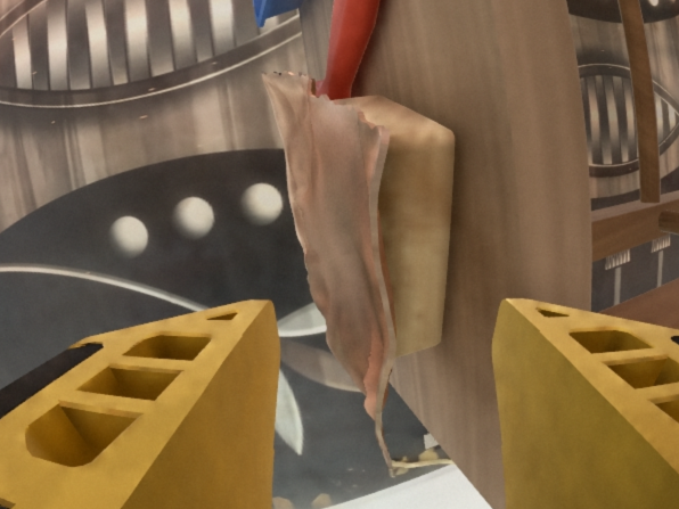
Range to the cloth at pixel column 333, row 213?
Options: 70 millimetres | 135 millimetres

135 millimetres

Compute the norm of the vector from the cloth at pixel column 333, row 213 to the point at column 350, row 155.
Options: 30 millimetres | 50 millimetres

30 millimetres

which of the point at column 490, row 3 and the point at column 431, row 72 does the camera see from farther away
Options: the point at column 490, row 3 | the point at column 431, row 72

the point at column 431, row 72

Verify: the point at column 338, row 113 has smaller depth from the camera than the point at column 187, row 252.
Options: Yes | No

Yes

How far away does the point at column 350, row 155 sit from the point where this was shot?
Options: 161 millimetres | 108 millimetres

108 millimetres

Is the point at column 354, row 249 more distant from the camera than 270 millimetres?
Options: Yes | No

No

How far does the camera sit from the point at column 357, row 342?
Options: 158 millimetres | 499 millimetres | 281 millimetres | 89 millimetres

158 millimetres

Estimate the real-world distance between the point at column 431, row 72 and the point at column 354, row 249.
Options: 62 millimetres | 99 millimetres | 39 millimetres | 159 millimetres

62 millimetres

